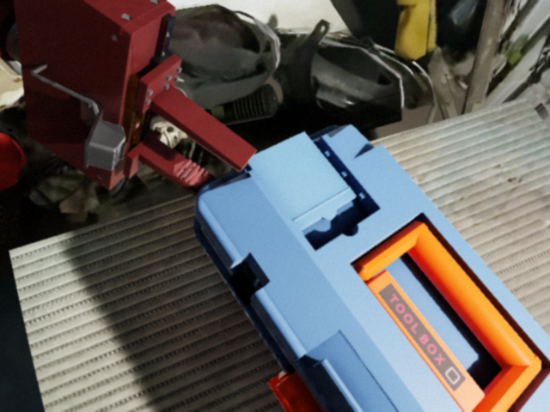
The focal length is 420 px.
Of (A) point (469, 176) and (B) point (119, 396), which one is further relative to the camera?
(A) point (469, 176)

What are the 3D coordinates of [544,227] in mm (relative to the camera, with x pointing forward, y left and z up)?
(513, -321, -25)

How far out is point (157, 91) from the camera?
0.273 metres

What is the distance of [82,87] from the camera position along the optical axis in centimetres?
27.6

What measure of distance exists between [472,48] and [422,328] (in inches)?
26.77

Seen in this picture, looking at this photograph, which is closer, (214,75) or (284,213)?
(284,213)

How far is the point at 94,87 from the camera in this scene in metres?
0.271

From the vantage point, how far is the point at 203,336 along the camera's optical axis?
0.422 meters

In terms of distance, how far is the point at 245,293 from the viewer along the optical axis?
0.316 metres

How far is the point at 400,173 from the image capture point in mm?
343

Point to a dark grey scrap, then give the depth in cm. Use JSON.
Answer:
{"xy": [365, 99], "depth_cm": 77.4}

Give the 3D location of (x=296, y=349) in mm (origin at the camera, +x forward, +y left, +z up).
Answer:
(272, -13, -93)

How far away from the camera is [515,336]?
0.301m

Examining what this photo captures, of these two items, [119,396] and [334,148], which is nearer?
[334,148]

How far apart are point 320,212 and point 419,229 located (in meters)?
0.078

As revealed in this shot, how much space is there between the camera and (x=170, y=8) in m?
0.252

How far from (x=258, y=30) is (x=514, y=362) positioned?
25.09 inches

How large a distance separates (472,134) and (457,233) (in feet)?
0.902
